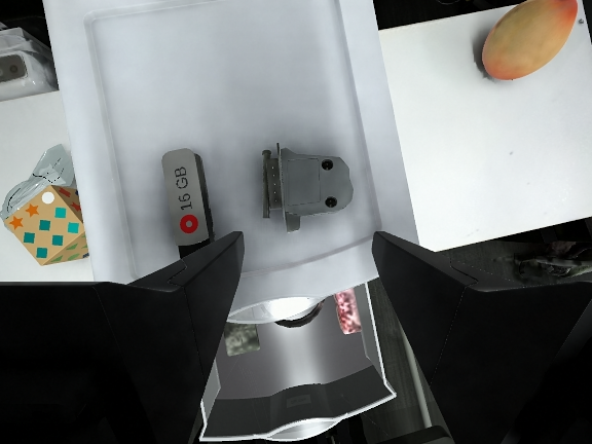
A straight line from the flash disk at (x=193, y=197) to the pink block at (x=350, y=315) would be 174 mm long.
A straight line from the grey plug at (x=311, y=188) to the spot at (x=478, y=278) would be 76 mm long.
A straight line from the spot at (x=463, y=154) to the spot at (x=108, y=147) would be 375 mm long.
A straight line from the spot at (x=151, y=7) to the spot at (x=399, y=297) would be 191 mm long.
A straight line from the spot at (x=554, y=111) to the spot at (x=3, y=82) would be 1152 mm long.
